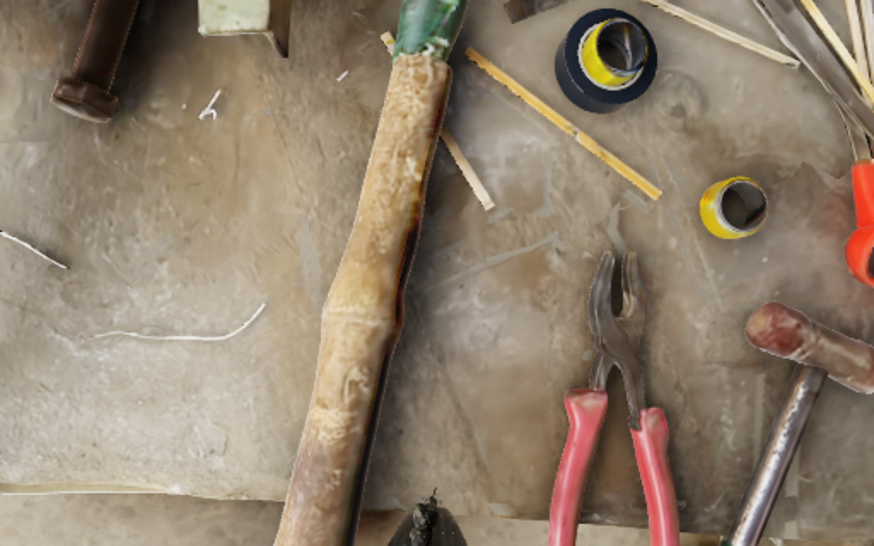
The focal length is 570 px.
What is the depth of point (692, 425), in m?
0.340
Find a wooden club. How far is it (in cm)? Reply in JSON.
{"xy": [407, 139], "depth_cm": 28.6}
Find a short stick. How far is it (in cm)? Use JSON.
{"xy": [634, 178], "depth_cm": 34.1}
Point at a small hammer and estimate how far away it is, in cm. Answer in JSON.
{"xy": [839, 352], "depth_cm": 32.7}
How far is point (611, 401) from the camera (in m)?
0.332
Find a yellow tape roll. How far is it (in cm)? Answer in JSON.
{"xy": [739, 185], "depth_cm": 34.3}
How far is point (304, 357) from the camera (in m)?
0.309
